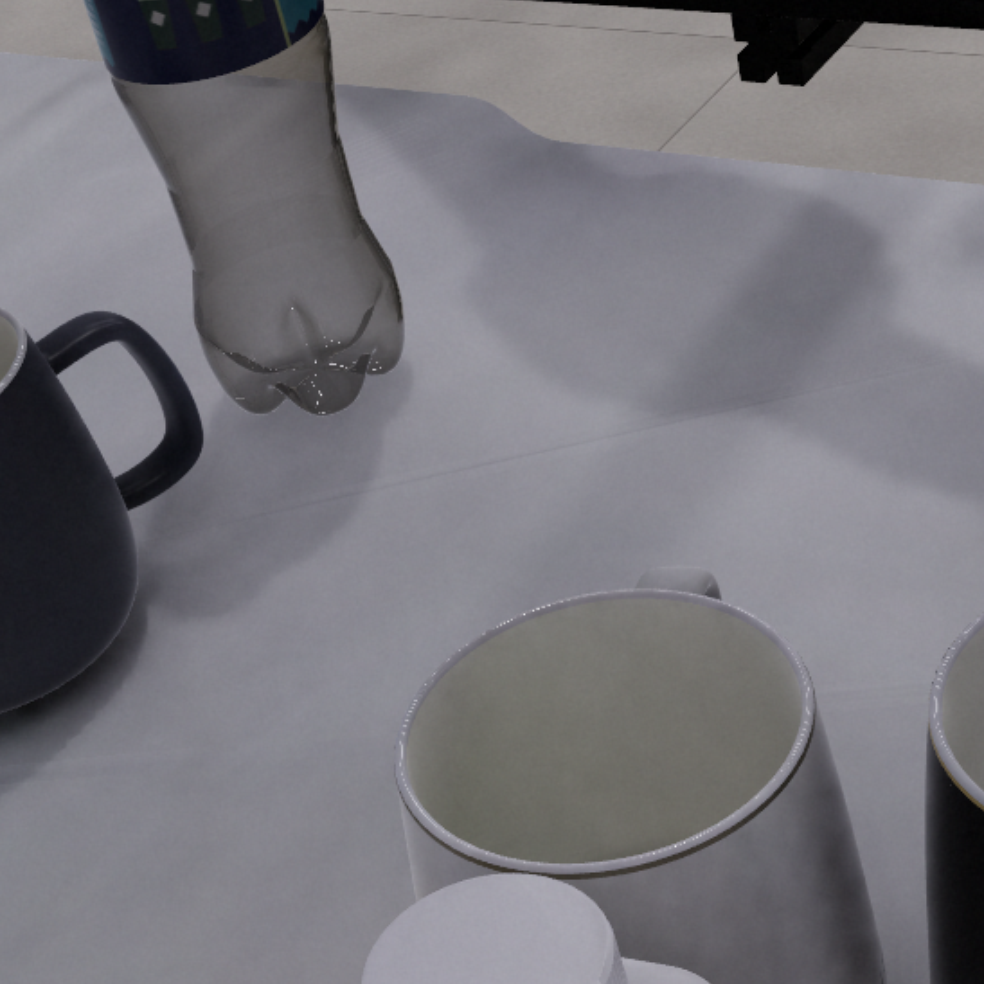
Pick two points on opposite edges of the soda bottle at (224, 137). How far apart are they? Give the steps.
True span ≈ 5.4 cm
Endpoints: (152, 158), (336, 106)
Apparent span = √((336 − 152)² + (158 − 106)²) = 191 px
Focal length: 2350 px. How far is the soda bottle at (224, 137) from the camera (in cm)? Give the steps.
Distance from the camera = focal length × true span / apparent span = 2350 × 5.4 / 191 = 66.4 cm
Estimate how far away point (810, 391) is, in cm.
68.1
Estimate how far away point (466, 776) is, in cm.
48.8
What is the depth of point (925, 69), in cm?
234.7
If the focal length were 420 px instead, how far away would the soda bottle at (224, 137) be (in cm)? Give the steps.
Distance from the camera = focal length × true span / apparent span = 420 × 5.4 / 191 = 11.9 cm
